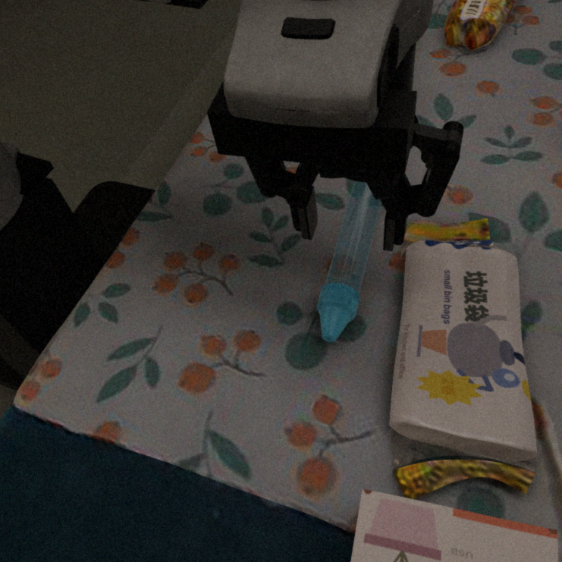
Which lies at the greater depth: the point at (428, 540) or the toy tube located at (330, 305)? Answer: The toy tube located at (330, 305) is more distant.
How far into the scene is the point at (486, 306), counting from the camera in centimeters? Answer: 42.7 centimetres or so.
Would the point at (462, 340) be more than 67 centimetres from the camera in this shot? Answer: No
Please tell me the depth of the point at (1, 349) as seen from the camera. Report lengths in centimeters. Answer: Its depth is about 76.0 centimetres.
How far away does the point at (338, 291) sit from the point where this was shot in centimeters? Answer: 44.5 centimetres.
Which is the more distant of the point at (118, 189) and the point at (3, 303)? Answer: The point at (118, 189) is farther.
